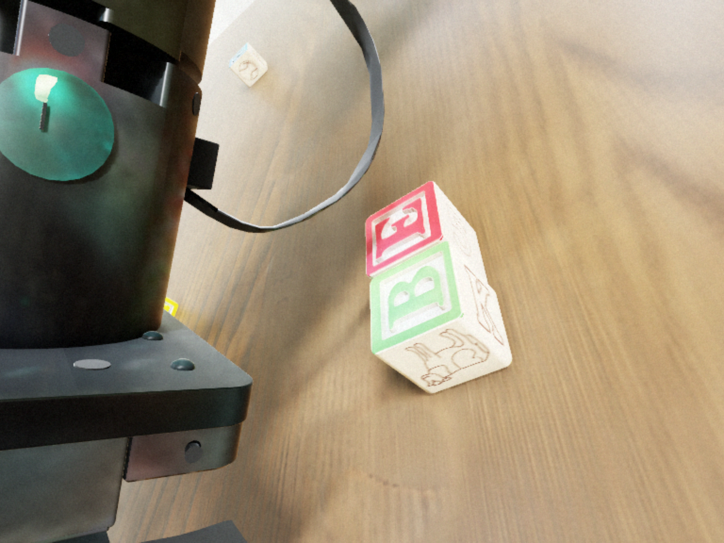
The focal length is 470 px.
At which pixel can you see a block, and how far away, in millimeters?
(425, 302), 134 millimeters

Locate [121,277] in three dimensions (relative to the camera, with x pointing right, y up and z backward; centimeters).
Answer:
(-4.4, -0.1, -8.8)

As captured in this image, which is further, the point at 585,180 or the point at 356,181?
the point at 585,180

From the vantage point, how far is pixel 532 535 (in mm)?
113

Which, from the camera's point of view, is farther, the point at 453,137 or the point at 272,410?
the point at 453,137

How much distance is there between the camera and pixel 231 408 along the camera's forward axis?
0.250 ft

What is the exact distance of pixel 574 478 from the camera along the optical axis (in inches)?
4.49

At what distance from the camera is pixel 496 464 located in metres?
0.128

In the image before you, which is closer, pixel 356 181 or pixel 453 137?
pixel 356 181

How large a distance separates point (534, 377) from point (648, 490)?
3.8cm

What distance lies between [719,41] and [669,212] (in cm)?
7.0

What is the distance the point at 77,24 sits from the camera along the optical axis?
0.075 m

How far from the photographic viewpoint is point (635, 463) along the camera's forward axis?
10.8 cm

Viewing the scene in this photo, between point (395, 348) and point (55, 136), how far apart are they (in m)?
0.092

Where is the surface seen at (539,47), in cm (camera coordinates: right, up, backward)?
(8.3, 10.5, -22.1)

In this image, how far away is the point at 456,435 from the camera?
0.140m

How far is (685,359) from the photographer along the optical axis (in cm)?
11.3

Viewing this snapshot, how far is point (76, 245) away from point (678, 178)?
155 mm
